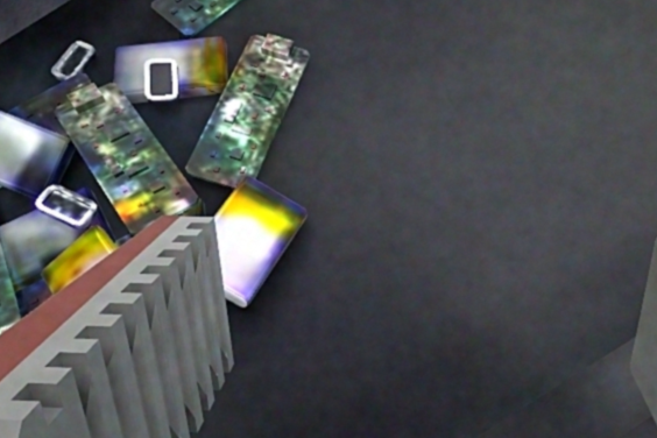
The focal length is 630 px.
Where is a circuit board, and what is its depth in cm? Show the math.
Position in the image: (131, 181)
Edge pixels: (96, 179), (158, 142)
Apparent size = sqrt((158 - 96)**2 + (179 - 142)**2) = 72 px
True size ~ 1.8 cm
Distance from the camera = focal length * true size / apparent size = 630 * 1.8 / 72 = 15.8 cm
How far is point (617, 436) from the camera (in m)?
0.121
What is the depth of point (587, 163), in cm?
17.3
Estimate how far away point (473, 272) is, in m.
0.161
